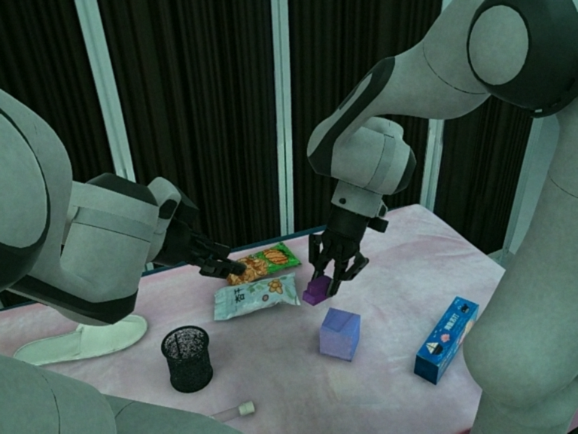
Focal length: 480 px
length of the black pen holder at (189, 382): 0.128 m.
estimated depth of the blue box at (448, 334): 0.970 m.
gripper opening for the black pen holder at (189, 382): 0.079 m.
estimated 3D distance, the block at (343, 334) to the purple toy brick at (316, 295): 0.107 m.
